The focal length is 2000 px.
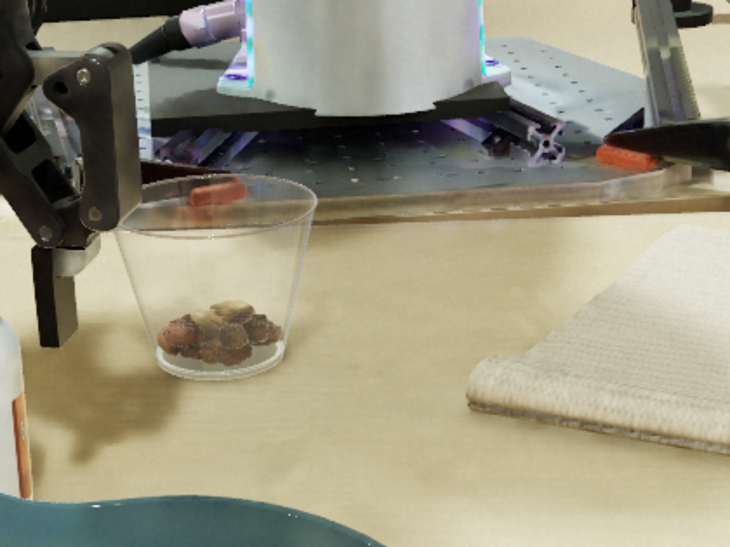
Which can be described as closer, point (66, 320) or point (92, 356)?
point (66, 320)

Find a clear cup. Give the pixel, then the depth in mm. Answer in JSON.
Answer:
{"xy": [235, 263], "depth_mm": 800}

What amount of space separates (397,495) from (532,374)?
0.281 feet

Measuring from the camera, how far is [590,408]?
76.0cm

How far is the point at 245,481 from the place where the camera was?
0.74 metres

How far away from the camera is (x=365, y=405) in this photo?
0.80 metres

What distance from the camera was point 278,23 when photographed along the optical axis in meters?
1.22

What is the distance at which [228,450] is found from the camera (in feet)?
2.51

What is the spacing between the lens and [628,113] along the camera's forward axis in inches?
51.43

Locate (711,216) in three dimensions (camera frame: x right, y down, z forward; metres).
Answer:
(0.175, -0.029, 1.018)

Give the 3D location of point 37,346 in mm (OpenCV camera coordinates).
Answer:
(-143, 32, 874)

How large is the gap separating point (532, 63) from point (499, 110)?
0.766ft

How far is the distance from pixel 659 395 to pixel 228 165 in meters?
0.52

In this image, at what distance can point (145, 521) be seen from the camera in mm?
636

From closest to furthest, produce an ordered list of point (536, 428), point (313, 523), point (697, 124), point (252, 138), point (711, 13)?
point (313, 523), point (536, 428), point (697, 124), point (252, 138), point (711, 13)

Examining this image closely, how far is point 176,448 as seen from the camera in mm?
767

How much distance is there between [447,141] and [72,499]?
57.7 centimetres

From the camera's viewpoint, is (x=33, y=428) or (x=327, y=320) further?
(x=327, y=320)
